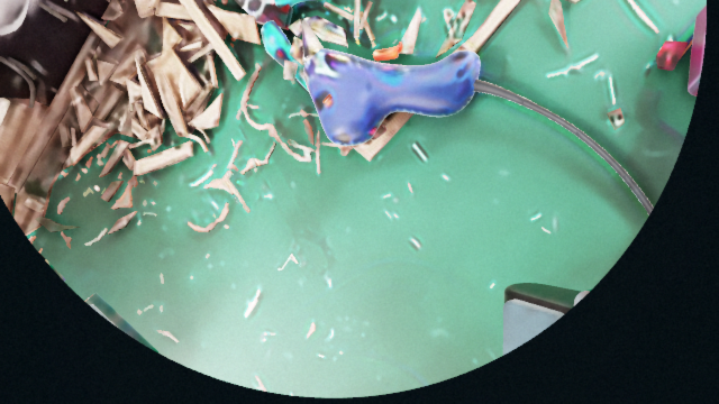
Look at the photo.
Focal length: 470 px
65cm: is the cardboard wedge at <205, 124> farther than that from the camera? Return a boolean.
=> false
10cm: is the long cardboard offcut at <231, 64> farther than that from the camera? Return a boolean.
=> true
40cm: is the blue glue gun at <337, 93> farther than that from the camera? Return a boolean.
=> false
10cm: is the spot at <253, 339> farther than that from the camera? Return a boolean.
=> true
